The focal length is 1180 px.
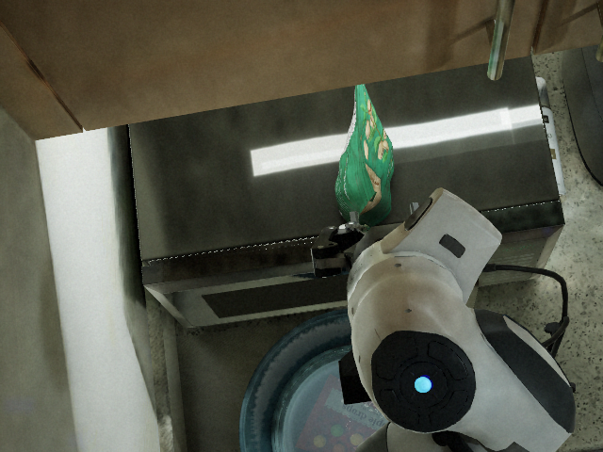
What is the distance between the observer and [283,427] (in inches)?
59.13

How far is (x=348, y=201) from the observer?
1.232 m

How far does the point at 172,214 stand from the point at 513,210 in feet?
1.261

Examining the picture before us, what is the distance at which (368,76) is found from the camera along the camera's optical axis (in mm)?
1034

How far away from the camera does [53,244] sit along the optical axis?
108.2cm

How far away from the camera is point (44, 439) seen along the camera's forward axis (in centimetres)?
96.1

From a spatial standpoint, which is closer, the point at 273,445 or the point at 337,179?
the point at 337,179

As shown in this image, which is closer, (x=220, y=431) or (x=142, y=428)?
(x=142, y=428)

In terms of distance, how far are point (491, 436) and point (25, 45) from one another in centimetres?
44.2

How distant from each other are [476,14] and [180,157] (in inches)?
20.37

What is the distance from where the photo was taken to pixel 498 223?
131.7 centimetres

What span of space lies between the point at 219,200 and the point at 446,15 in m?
0.484

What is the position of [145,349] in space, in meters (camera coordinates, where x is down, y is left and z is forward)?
(0.153, 0.193, 1.462)

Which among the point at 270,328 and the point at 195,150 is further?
the point at 270,328

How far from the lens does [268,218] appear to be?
134.2 centimetres

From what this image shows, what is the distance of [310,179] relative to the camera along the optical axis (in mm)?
1350

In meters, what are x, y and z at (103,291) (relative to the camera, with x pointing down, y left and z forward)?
(0.070, 0.212, 1.266)
